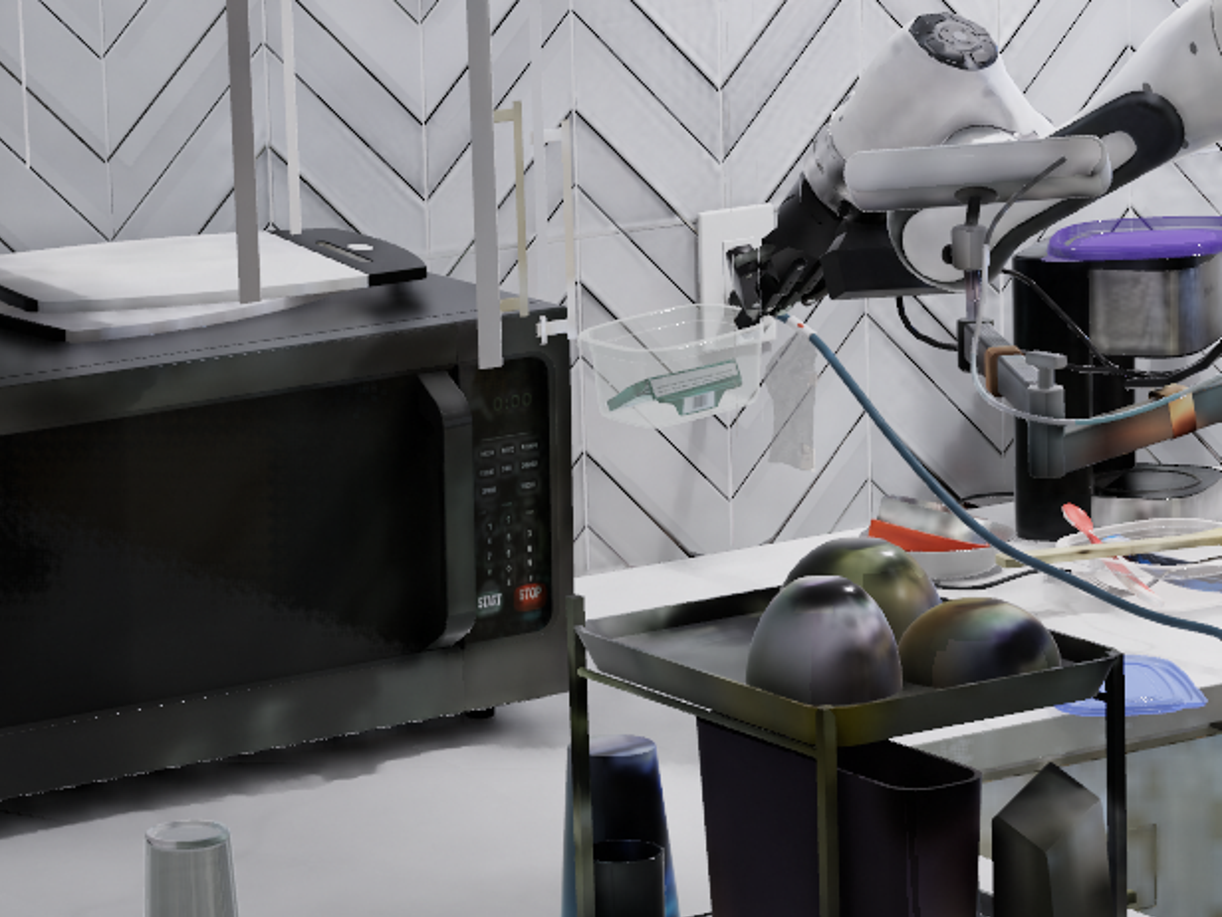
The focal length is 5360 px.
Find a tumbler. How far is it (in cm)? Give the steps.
Position in the image: (201, 886)
Opposite edges: (145, 886), (236, 886)
Apparent size = 236 - 145 = 91 px
True size ≈ 5.8 cm
Depth = focal length × true size / apparent size = 5360 × 5.8 / 91 = 341.6 cm
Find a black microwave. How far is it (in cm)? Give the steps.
Position in the image: (284, 487)
Opposite edges: (133, 337), (152, 771)
Apparent size = √((152 - 133)² + (771 - 337)²) = 434 px
True size ≈ 31.8 cm
Depth = focal length × true size / apparent size = 5360 × 31.8 / 434 = 392.7 cm
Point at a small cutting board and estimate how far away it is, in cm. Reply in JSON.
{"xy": [108, 270], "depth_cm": 413.5}
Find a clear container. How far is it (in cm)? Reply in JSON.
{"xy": [651, 354], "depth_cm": 424.1}
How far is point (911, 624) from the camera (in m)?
3.299
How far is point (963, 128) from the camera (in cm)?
414.1
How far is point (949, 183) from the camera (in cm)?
357.8
